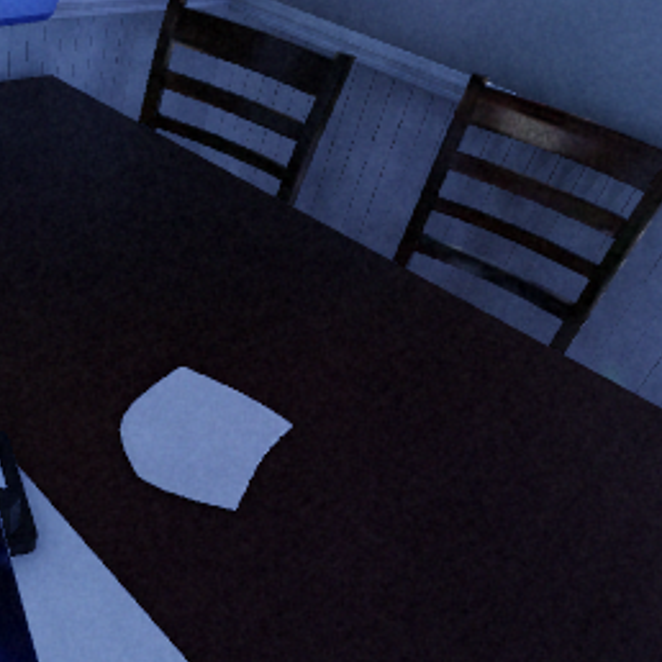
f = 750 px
Tell me which of the spot at pixel (332, 306) and the spot at pixel (434, 524) is more distant from the lens. Reply in plain English.
Answer: Ranking the spot at pixel (332, 306) and the spot at pixel (434, 524) by depth, the farther comes out as the spot at pixel (332, 306).
Tell me which of the flat white sheet at (193, 440) and the spot at pixel (532, 83) is more distant from the lens. Reply in plain English.
Answer: Ranking the flat white sheet at (193, 440) and the spot at pixel (532, 83) by depth, the farther comes out as the spot at pixel (532, 83).
Tell me which of the spot at pixel (296, 478) and the spot at pixel (337, 219) is more distant from the lens. Reply in plain English.
Answer: Ranking the spot at pixel (296, 478) and the spot at pixel (337, 219) by depth, the farther comes out as the spot at pixel (337, 219).
